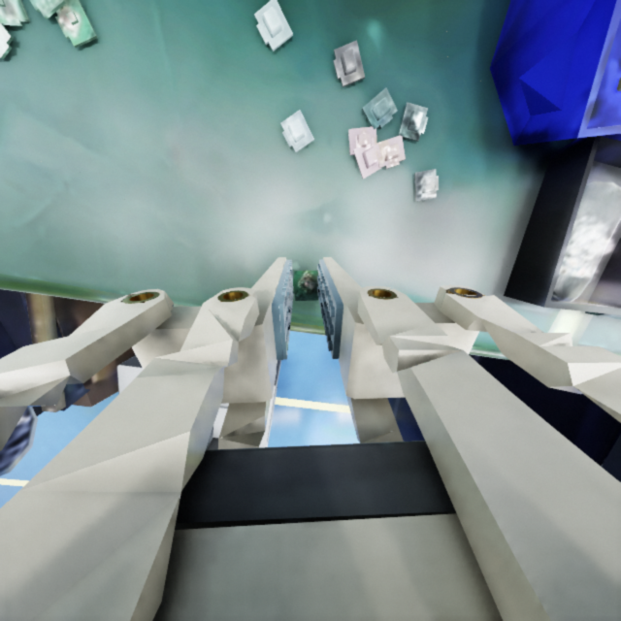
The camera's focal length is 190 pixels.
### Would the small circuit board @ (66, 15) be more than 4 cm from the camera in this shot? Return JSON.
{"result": true}

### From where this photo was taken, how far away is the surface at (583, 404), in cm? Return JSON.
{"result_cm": 27.3}

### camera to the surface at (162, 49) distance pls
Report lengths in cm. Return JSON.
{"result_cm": 10.1}

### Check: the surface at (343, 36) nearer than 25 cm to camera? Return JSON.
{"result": true}

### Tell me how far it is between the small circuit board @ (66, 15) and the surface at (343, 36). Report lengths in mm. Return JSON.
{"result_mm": 139}

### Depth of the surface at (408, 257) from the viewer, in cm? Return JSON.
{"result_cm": 13.4}

